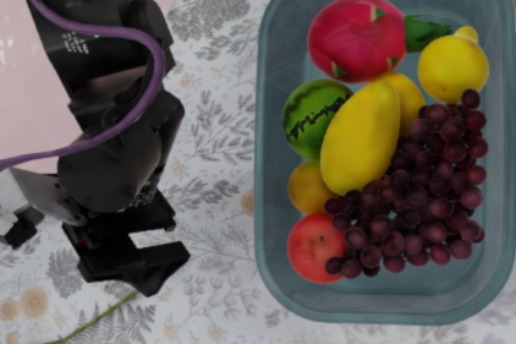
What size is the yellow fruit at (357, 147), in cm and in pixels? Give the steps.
Physical size ≈ 11.8 cm
Edges: (339, 195), (383, 81)
Size in pixels = √((383 - 339)² + (195 - 81)²) = 122 px
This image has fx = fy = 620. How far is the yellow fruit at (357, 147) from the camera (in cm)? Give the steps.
Distance = focal length × physical size / size in pixels = 620 × 11.8 / 122 = 60.0 cm
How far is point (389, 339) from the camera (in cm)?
67.3
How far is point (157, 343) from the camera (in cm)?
74.3
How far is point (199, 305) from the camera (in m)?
0.733
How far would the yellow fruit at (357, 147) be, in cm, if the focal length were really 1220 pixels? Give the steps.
Distance = focal length × physical size / size in pixels = 1220 × 11.8 / 122 = 118.0 cm
